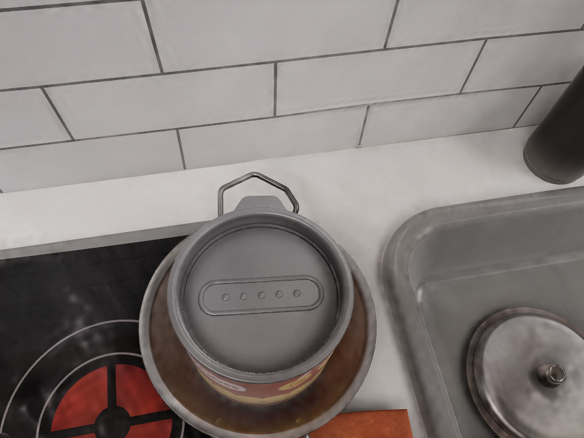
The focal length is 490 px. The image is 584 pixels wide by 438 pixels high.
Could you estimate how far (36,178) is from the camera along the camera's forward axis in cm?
25.6

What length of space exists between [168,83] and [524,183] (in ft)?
0.666

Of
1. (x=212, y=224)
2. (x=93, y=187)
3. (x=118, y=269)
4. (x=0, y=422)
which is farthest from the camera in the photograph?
(x=93, y=187)

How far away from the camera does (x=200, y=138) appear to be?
0.829 ft

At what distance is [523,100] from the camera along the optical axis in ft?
0.908

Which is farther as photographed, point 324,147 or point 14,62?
point 324,147

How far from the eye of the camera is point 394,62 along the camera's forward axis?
23.1 cm

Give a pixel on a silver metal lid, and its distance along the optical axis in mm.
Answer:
(556, 396), 275 mm

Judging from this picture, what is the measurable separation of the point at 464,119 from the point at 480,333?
130 millimetres

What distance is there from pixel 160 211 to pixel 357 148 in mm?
118

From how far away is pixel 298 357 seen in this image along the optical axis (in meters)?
0.168

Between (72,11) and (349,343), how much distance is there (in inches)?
6.69

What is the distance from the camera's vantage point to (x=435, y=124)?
0.281 meters

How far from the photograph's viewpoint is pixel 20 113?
0.703 ft

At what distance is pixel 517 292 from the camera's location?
1.038 ft

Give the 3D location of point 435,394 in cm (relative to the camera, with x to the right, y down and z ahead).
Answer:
(6.3, 7.8, 21.6)

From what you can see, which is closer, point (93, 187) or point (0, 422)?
point (0, 422)

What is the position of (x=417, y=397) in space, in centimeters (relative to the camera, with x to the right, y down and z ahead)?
(5.7, 8.0, 21.9)
